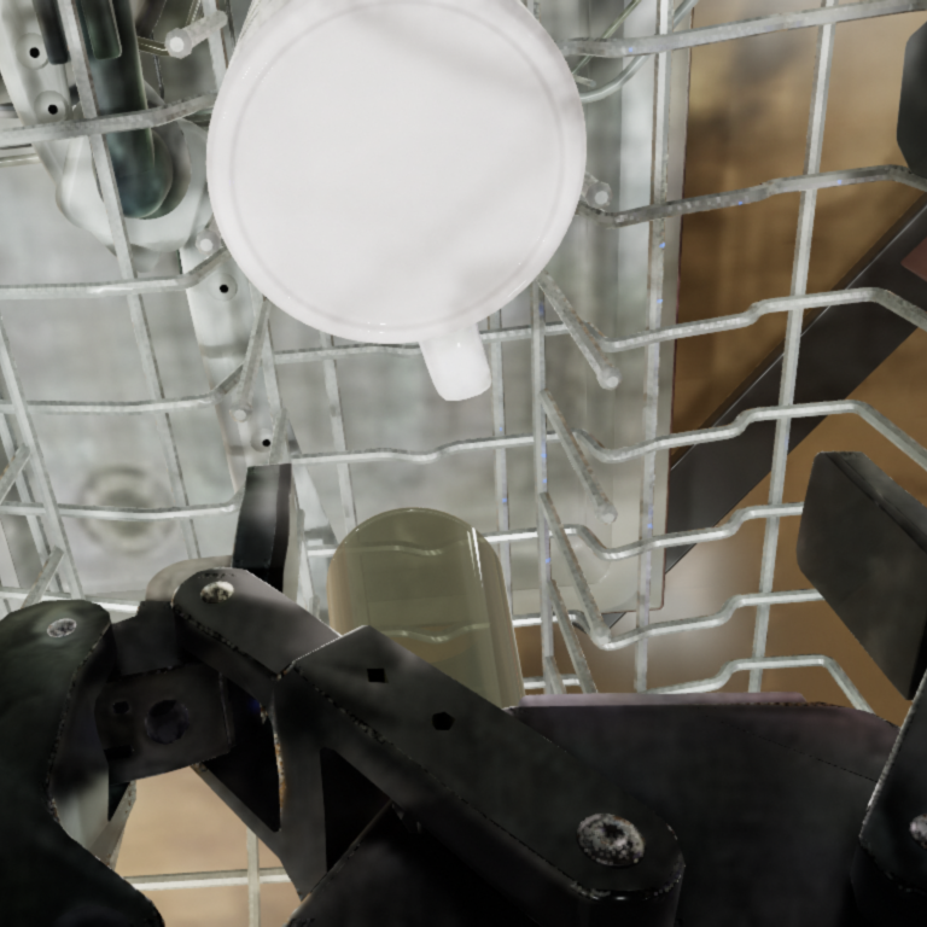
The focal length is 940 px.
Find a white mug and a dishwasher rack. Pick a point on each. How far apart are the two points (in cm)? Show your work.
White mug: at (312, 157), depth ≈ 20.1 cm
Dishwasher rack: at (124, 133), depth ≈ 28.6 cm
Difference across the image ≈ 6.8 cm
Depth difference = 28.6 - 20.1 = 8.5 cm
Distance = √(difference across the image² + depth difference²) = √(6.8² + 8.5²) = 10.9 cm
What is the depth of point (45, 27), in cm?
26.6
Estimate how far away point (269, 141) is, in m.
0.199
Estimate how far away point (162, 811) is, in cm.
124.2
